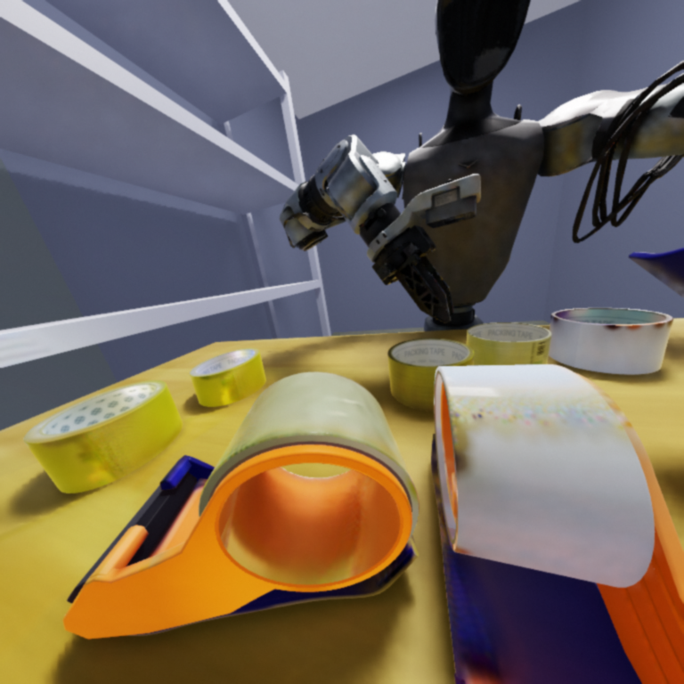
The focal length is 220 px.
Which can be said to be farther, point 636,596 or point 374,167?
point 374,167

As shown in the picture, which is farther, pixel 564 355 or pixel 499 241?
pixel 499 241

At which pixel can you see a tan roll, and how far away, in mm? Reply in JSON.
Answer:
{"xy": [321, 399], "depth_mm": 96}

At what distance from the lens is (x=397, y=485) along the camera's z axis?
0.078 m

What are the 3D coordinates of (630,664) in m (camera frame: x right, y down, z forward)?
(0.094, 0.105, 0.070)

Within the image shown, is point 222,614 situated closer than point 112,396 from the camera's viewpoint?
Yes

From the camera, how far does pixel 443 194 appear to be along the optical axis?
19.6 cm

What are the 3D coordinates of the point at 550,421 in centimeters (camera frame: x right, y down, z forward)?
(7.2, 2.8, 7.5)

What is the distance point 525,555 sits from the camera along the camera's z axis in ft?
0.242

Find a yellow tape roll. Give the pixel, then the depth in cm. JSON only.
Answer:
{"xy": [101, 429], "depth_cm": 17.5}

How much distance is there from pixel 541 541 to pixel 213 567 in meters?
0.118

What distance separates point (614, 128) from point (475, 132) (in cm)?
16.2

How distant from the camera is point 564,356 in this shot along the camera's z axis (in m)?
0.253

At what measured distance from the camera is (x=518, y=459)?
73 millimetres

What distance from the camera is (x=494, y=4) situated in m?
0.268

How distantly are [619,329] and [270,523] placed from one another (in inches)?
13.33

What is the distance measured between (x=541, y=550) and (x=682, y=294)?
18.8 cm

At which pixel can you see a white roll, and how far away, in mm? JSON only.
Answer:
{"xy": [558, 443], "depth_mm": 72}

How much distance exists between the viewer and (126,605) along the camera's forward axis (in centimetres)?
8.8

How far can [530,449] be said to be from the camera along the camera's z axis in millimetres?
73
